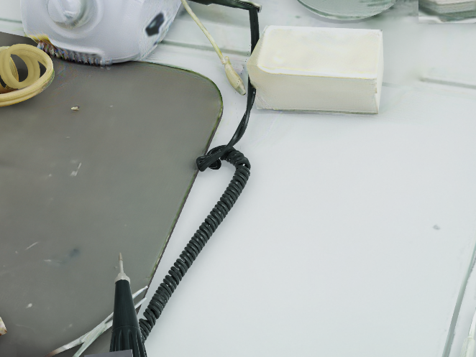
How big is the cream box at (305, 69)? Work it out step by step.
Real size ~ 9.2 cm
Opposite edges: (246, 67), (383, 72)
Apparent size = sqrt((383 - 246)**2 + (72 - 67)**2) = 137 px
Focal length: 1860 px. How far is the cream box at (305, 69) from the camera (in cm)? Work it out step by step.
Depth = focal length * real size / apparent size = 1860 * 9.2 / 137 = 124.9 cm
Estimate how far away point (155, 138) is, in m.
1.31
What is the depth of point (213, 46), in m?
1.32
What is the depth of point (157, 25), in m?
1.34
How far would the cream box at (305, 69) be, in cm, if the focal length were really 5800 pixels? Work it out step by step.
Depth = focal length * real size / apparent size = 5800 * 9.2 / 137 = 389.5 cm
